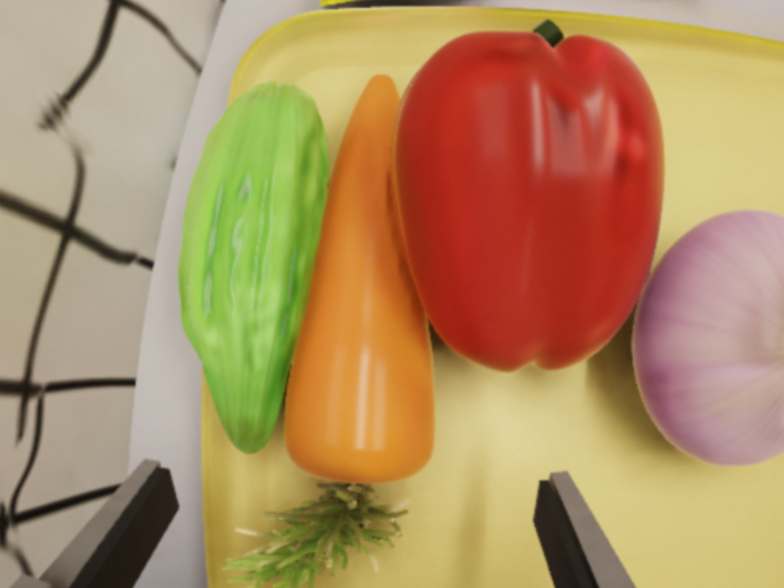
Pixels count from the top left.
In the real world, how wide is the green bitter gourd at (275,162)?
0.042 m
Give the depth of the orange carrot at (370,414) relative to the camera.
0.130 m
